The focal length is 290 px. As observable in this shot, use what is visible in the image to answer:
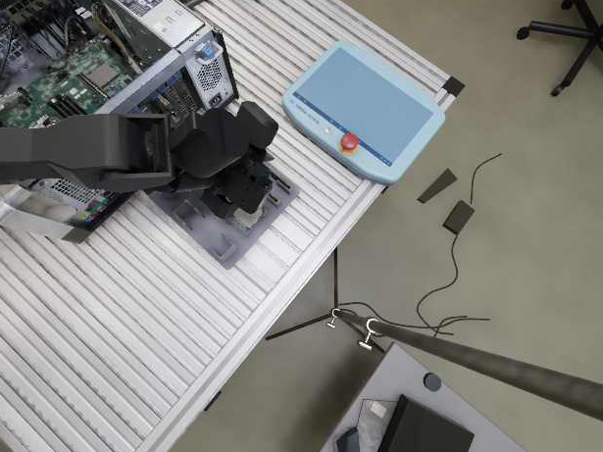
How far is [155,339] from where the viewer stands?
20.39 inches

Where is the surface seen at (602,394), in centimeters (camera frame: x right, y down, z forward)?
(18.3, 10.3, 16.7)

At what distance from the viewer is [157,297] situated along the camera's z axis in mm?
532

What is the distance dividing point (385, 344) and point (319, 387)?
308mm

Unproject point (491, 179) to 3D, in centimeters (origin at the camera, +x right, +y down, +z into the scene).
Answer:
(88.7, -21.3, 131.6)

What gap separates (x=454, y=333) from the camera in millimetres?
1147

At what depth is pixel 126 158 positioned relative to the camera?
29.7 cm

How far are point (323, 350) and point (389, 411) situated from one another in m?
0.405

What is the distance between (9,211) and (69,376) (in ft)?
0.956

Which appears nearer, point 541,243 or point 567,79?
point 541,243

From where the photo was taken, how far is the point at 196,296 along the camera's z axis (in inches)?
20.98

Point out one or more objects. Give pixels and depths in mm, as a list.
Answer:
- teach pendant (358, 131): 579 mm
- dark angular block (352, 448): 703 mm

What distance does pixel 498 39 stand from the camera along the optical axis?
1.515 meters

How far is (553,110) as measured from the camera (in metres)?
1.415

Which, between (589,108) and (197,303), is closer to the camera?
(197,303)

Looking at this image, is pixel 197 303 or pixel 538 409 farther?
pixel 538 409

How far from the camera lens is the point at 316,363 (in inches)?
43.89

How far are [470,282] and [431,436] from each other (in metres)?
0.698
